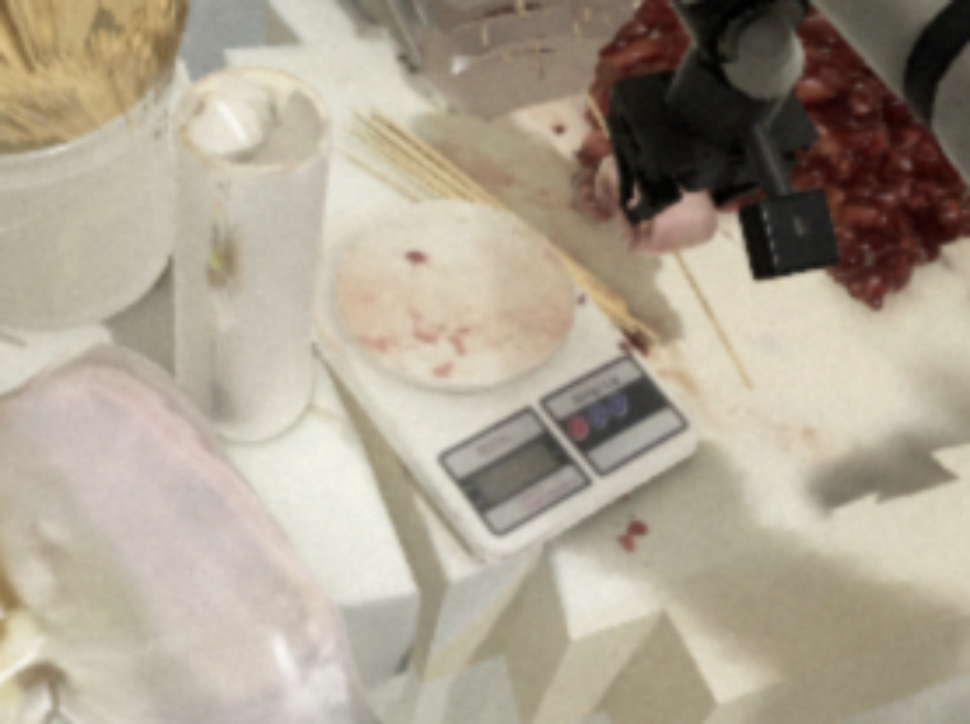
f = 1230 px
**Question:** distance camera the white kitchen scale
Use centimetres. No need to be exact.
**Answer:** 71 centimetres

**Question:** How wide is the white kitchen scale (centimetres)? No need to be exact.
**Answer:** 23 centimetres

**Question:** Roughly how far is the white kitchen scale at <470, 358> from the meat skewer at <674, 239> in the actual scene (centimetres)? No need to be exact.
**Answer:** 15 centimetres

